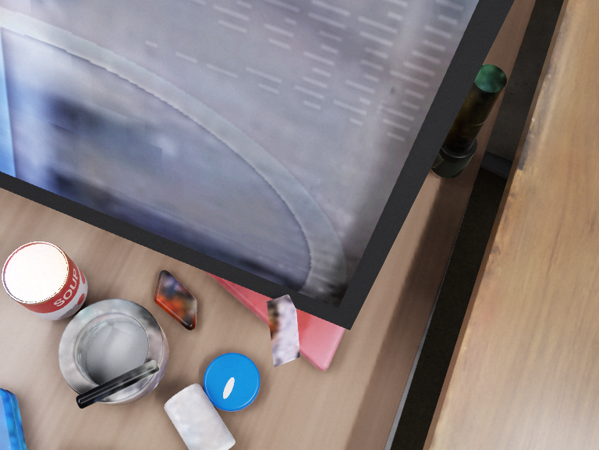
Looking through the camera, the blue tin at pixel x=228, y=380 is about 0.673 m away.
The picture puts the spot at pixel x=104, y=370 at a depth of 0.685 m.
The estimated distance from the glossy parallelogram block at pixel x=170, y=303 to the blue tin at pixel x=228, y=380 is 0.110 m.
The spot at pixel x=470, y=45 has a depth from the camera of 0.371 m.
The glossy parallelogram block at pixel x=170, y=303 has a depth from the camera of 0.704 m.
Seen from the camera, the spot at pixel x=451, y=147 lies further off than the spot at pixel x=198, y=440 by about 0.104 m.
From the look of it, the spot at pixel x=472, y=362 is 0.599 m from the camera.
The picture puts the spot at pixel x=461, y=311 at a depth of 1.544 m.
